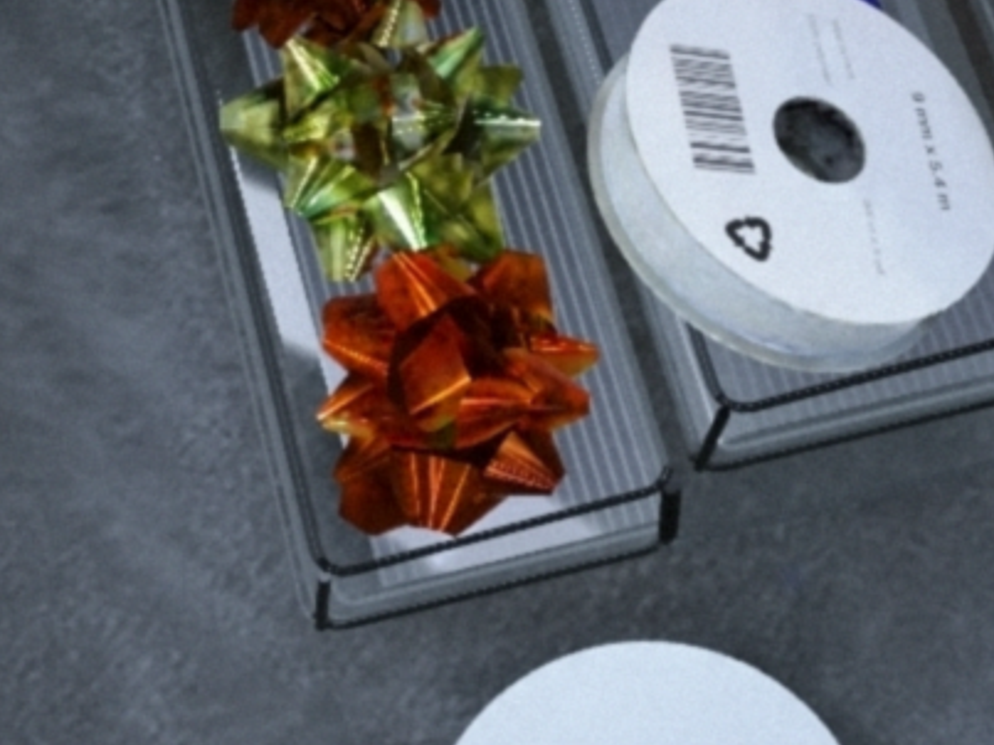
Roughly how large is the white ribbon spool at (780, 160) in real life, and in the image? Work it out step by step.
Physical span ≈ 8.0 cm
Edge pixels: (644, 23), (938, 318)
Span in the image = √((938 - 644)² + (318 - 23)²) = 416 px
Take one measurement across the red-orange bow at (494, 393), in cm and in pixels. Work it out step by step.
Physical span ≈ 5.1 cm
Edge pixels: (335, 389), (589, 396)
Span in the image = √((589 - 335)² + (396 - 389)²) = 254 px
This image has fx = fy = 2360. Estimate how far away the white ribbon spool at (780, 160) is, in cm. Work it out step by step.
Depth = focal length · physical span / span in the image = 2360 · 8.0 / 416 = 45.4 cm
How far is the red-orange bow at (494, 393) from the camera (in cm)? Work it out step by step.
Depth = focal length · physical span / span in the image = 2360 · 5.1 / 254 = 47.4 cm
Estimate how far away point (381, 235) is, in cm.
49.6
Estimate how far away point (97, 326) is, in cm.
51.4
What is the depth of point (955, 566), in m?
0.50
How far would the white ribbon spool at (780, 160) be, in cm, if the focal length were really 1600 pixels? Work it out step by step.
Depth = focal length · physical span / span in the image = 1600 · 8.0 / 416 = 30.8 cm
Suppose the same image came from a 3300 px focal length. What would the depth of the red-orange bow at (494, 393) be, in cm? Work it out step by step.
Depth = focal length · physical span / span in the image = 3300 · 5.1 / 254 = 66.3 cm
